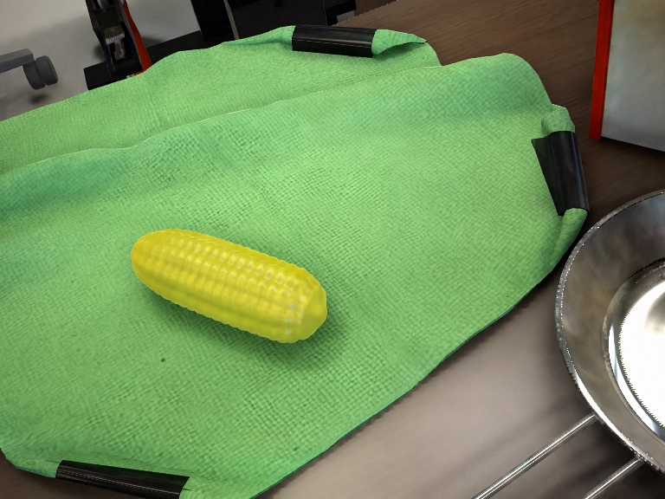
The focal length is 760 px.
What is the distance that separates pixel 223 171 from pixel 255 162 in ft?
0.054

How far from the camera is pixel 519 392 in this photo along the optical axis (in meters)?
0.287

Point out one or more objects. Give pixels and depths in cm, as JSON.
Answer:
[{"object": "yellow corn cob", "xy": [235, 290], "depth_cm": 29.7}]

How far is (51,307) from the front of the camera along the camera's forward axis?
343 millimetres

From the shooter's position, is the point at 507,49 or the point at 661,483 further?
the point at 507,49

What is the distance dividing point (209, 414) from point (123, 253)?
100mm

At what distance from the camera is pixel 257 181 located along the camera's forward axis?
372mm

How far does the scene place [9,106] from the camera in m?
1.622

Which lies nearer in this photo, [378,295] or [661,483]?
[661,483]

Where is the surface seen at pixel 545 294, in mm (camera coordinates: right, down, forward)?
(88, 18, 313)

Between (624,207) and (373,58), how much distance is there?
17.3cm

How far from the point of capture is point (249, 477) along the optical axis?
276 mm

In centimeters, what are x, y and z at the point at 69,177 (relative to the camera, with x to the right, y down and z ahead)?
(-13.1, -3.6, 38.1)

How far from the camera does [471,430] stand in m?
0.280

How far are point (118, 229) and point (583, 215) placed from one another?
0.215 metres

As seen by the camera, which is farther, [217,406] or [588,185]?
[588,185]

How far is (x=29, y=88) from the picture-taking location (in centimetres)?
165.3

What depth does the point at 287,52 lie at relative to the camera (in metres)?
0.440
